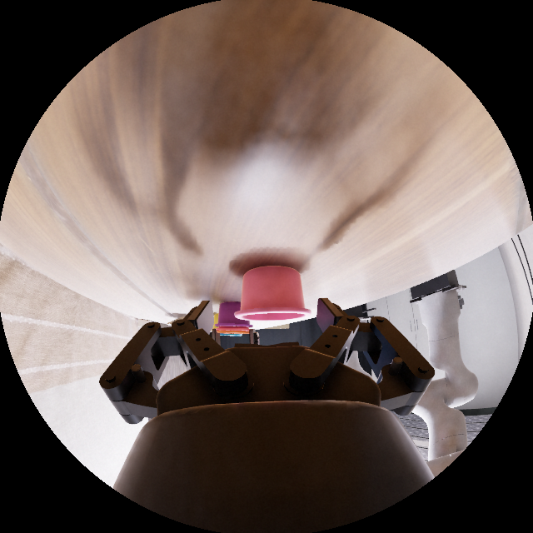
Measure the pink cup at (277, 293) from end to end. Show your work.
Actual size ~ 5.6 cm
Edge pixels: (241, 293), (302, 293)
Size in the image = 302 - 241 = 61 px
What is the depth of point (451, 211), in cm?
8.1
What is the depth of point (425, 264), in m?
0.17
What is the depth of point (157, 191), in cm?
7.6
